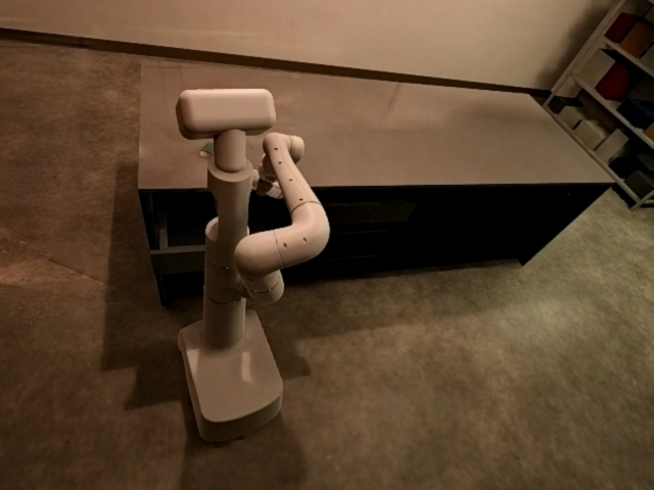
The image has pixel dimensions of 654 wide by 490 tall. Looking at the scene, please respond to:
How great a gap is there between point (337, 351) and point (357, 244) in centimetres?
59.9

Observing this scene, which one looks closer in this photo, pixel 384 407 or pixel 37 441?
pixel 37 441

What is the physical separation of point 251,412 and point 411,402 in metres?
0.897

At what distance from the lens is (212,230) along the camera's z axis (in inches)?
45.68

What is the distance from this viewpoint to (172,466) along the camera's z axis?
5.191ft

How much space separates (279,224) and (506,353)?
1.638 m

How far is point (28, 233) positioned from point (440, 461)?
8.156ft

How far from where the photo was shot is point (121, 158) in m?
2.576

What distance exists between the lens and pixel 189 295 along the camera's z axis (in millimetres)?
2074

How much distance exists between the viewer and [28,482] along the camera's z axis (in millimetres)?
1445

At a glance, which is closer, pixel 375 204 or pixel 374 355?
pixel 375 204

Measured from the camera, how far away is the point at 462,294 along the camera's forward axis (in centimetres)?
253.7

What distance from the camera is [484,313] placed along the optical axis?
247.9 centimetres

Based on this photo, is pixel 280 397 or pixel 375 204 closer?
pixel 280 397

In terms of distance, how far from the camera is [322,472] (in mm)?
1697

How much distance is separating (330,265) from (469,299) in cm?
103.3

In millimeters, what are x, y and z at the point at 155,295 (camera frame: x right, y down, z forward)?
(-921, 272, 2029)

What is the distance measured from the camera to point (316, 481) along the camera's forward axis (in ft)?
5.477

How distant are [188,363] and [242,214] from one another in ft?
2.817

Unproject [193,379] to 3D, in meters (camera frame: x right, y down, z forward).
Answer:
(-0.549, 0.553, 1.552)

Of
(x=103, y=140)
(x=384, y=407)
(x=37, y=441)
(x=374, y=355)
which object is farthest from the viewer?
(x=103, y=140)

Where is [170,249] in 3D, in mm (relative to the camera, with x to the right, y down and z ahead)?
(-580, 17, 1394)

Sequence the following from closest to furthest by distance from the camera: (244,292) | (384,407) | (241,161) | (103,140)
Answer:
(241,161), (244,292), (384,407), (103,140)
